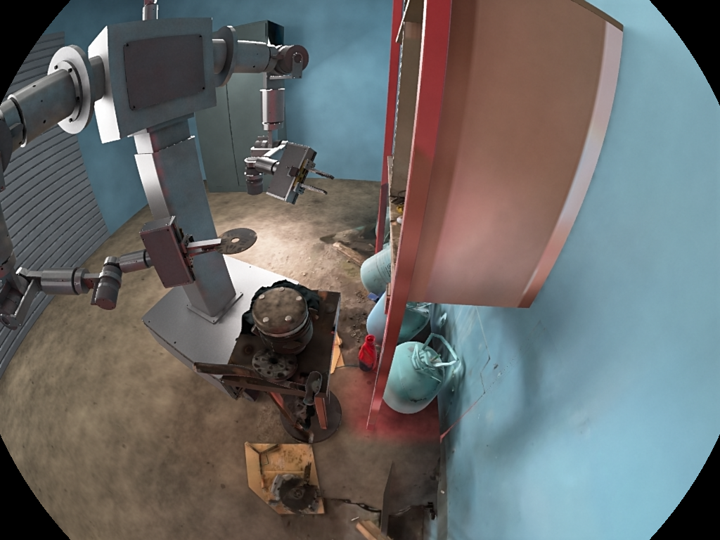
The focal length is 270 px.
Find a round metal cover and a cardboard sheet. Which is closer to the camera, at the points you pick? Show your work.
Round metal cover: pixel (271, 310), depth ≈ 54.3 cm
Cardboard sheet: pixel (288, 460), depth ≈ 88.2 cm
Compare the depths: 54.3 < 88.2
Closer to the camera: round metal cover
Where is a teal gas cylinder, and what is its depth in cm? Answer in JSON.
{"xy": [408, 370], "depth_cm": 89.8}
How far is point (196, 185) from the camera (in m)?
0.685
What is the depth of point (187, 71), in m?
0.480
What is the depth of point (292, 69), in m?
0.753
